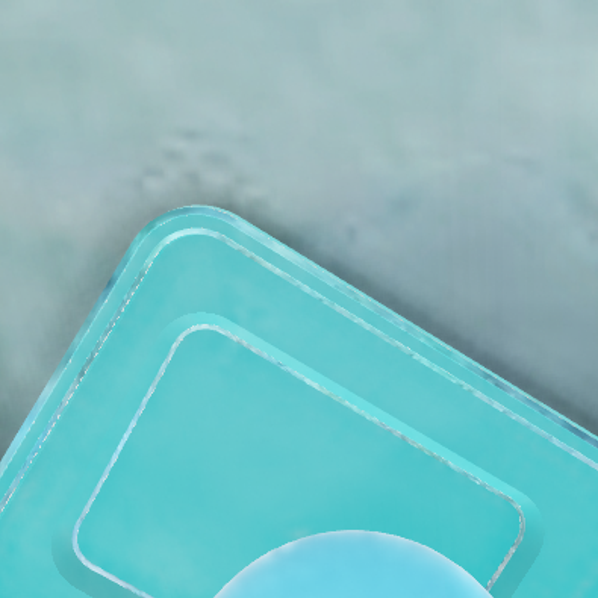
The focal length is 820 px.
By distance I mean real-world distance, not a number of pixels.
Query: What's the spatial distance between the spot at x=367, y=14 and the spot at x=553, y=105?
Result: That's roughly 0.047 m.
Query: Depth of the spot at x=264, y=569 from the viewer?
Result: It's 0.133 m away.
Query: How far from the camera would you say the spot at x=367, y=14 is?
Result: Looks like 0.187 m.
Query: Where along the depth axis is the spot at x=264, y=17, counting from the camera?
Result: About 0.188 m from the camera.
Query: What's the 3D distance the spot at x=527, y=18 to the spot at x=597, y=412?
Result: It's about 0.093 m.
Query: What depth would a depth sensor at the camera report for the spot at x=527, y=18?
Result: I'd say 0.185 m.
